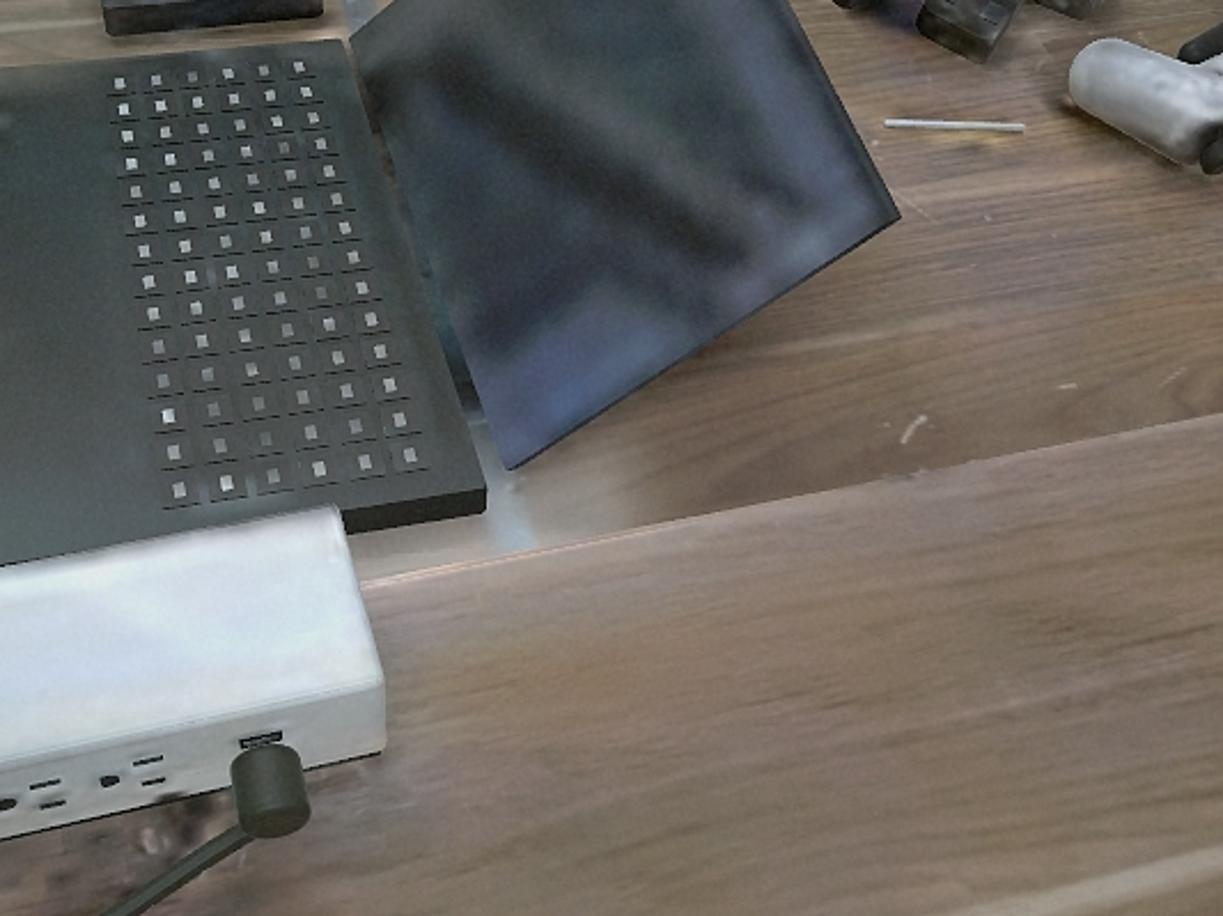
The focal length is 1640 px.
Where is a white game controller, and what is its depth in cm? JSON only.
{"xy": [1210, 122], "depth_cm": 82.2}
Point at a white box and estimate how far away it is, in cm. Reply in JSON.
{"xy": [221, 660], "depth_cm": 49.7}
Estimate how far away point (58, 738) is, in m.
0.477
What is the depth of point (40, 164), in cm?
76.4
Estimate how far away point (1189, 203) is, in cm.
84.2
